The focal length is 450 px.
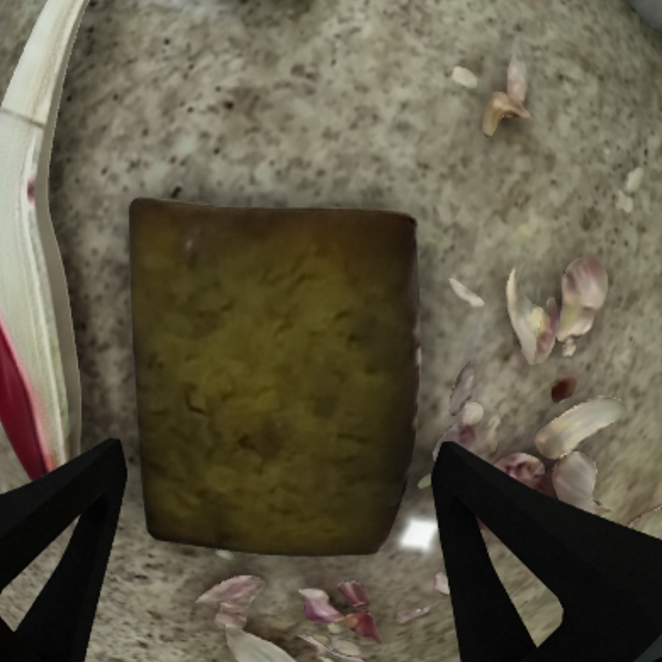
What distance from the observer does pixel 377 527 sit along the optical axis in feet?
0.380

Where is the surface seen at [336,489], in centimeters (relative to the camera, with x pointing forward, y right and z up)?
(11.0, 0.2, -4.1)

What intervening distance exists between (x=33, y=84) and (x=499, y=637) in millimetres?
167

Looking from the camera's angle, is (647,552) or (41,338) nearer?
(647,552)

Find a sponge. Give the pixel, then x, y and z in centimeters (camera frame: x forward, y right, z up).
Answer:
(260, 445), at (10.5, -1.6, -2.8)

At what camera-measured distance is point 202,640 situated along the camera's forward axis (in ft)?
0.473

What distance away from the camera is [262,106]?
104mm

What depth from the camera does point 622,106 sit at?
11.7 cm

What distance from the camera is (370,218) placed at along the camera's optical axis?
9.8cm

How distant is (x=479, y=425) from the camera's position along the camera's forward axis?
0.133 metres

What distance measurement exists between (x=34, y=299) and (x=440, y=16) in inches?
5.25

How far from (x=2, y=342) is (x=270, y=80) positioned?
0.095 metres

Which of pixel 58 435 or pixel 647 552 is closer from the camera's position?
pixel 647 552

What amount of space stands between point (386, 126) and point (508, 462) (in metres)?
0.107

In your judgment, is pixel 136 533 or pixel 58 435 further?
pixel 136 533

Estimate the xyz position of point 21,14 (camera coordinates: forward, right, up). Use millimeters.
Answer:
(87, -94, 93)

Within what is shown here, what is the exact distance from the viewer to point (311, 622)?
146mm

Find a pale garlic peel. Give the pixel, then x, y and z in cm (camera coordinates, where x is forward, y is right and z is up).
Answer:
(591, 418), at (12.1, 8.0, -3.0)

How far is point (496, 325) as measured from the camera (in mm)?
126
